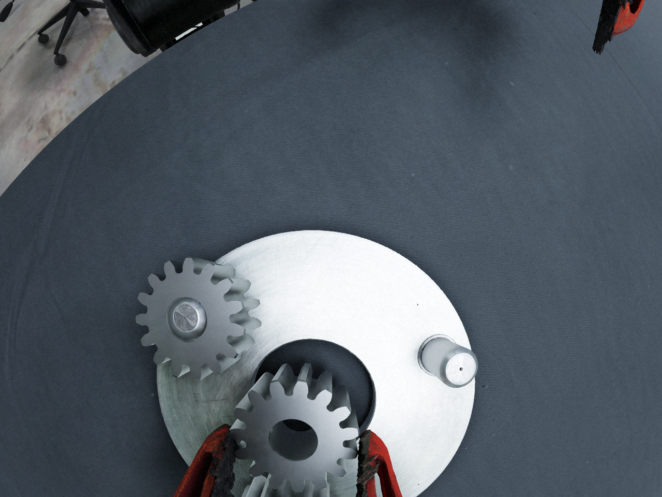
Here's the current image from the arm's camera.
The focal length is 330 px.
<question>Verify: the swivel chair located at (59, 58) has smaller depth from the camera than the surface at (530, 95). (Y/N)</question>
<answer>N</answer>
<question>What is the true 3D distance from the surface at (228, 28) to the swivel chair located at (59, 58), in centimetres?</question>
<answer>approximately 184.5cm</answer>
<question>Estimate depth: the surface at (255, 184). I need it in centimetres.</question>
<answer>approximately 14.2cm</answer>
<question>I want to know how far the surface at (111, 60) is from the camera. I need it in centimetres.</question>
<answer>approximately 115.1cm</answer>
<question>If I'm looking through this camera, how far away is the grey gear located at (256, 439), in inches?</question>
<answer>approximately 3.7in</answer>
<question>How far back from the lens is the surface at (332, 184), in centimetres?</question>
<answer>approximately 14.2cm</answer>
